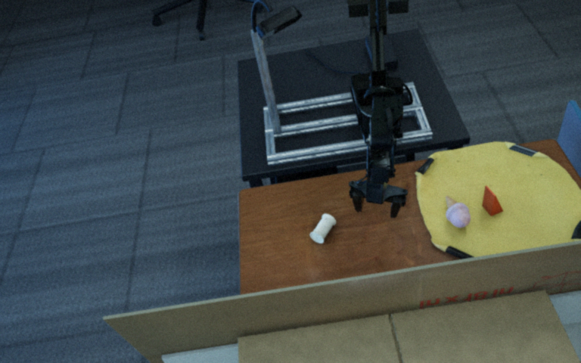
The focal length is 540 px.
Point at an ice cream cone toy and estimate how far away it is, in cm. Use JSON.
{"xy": [457, 212], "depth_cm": 97.3}
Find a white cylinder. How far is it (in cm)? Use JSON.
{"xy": [318, 233], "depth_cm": 100.3}
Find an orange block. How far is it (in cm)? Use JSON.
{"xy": [492, 206], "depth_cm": 98.4}
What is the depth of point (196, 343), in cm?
90.4
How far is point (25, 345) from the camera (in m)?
1.787
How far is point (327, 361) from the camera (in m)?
0.838
